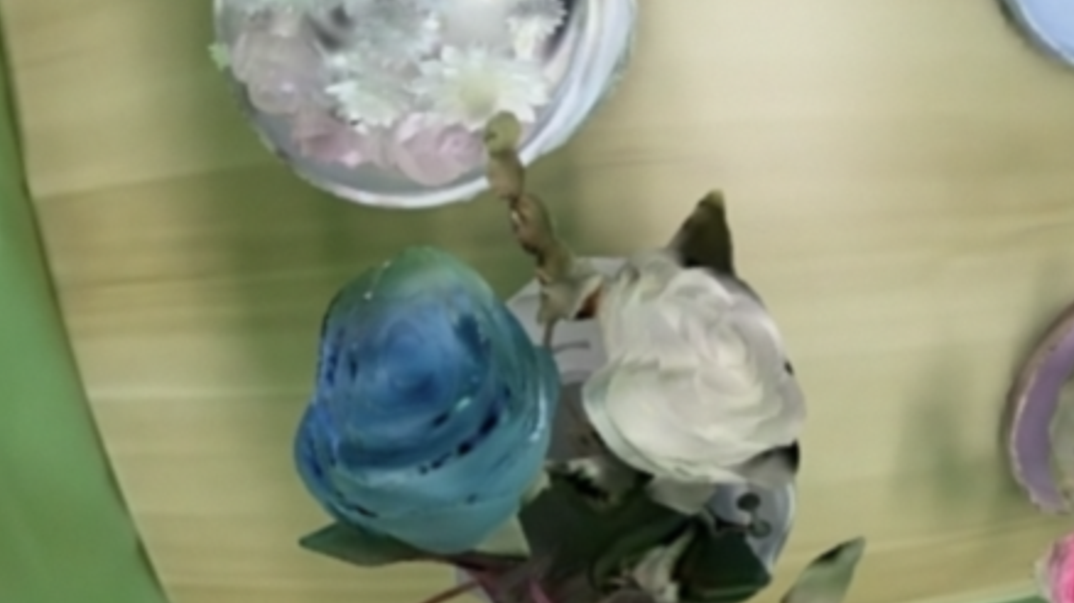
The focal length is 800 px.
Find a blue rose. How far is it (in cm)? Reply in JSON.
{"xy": [459, 442], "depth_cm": 10.1}
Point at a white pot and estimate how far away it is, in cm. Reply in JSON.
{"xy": [332, 11], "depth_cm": 14.7}
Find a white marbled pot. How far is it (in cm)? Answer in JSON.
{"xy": [660, 462], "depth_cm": 12.8}
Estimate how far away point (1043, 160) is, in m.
0.274
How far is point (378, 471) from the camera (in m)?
0.099
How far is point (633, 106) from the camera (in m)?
0.268
